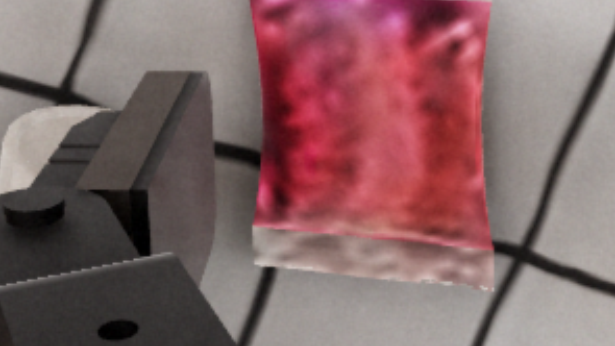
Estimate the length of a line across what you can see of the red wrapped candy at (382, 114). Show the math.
True size: about 3.2 cm
Edges: (262, 116), (481, 114)
Apparent size = sqrt((481 - 262)^2 + (116 - 114)^2) = 219 px
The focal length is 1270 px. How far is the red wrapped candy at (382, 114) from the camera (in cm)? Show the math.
Depth = focal length * true size / apparent size = 1270 * 3.2 / 219 = 18.6 cm
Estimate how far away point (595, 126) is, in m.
0.199
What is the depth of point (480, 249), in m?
0.198
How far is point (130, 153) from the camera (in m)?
0.120
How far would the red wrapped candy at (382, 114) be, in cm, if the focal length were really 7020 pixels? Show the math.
Depth = focal length * true size / apparent size = 7020 * 3.2 / 219 = 102.6 cm
